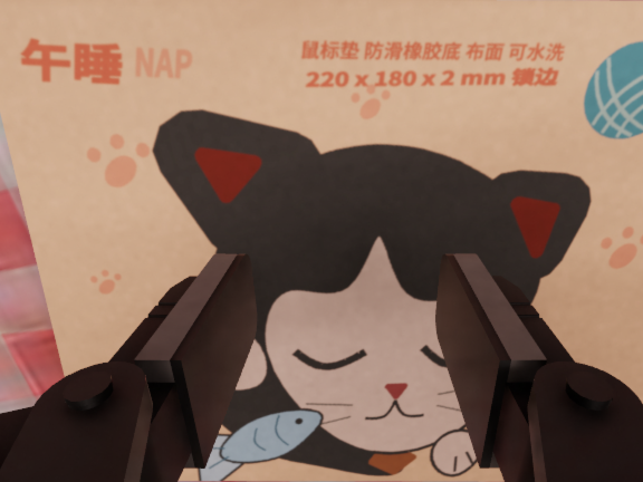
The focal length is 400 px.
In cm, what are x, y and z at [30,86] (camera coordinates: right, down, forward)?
(-10.2, -5.5, 15.2)

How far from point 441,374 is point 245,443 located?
0.312ft

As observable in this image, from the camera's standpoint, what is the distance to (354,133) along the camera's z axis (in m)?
0.147

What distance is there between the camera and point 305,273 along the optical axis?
163 millimetres

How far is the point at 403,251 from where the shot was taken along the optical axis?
15.8 centimetres

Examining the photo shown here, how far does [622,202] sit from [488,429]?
0.131m

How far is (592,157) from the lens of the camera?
142mm

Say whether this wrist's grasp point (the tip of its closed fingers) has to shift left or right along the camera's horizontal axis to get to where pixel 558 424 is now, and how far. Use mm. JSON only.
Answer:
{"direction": "right", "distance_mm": 21}

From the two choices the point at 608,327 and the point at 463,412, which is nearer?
the point at 463,412

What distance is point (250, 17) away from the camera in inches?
5.48

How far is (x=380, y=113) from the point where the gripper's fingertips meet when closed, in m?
0.082

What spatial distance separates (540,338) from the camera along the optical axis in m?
0.064

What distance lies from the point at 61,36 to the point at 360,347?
0.518 feet

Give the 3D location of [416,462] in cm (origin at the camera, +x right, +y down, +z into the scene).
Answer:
(4.5, 10.3, 18.5)

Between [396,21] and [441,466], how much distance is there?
7.44 inches

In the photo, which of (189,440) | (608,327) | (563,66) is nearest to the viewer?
(189,440)

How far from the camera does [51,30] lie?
0.146 metres

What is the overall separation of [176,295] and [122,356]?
0.059ft

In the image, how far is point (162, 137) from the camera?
0.502 feet

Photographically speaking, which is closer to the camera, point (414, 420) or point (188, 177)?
point (188, 177)

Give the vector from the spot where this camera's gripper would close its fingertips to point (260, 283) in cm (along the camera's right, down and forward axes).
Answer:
(-3.0, 0.4, 7.6)

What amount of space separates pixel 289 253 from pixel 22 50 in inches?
4.55

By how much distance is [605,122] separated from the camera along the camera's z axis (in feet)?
0.454

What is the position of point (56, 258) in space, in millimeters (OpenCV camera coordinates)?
(-105, 7, 170)

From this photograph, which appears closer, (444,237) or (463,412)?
(463,412)

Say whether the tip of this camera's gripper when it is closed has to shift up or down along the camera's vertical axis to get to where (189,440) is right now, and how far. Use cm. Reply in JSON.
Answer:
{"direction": "down", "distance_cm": 1.7}

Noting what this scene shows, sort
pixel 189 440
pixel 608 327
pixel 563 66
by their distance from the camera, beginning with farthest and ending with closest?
pixel 608 327, pixel 563 66, pixel 189 440
